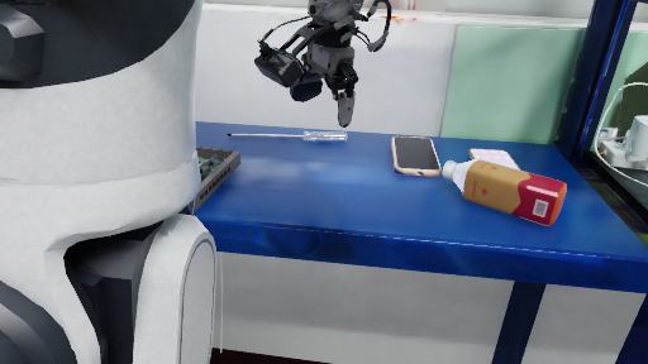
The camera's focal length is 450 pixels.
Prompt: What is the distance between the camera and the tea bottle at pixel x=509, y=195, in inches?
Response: 26.4in.

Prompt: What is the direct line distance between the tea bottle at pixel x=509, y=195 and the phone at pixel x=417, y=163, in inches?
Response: 7.3in.

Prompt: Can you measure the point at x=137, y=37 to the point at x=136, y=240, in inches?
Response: 6.4in.

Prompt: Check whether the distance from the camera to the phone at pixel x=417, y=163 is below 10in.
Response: No.

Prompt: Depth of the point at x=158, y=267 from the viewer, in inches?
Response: 15.0in.

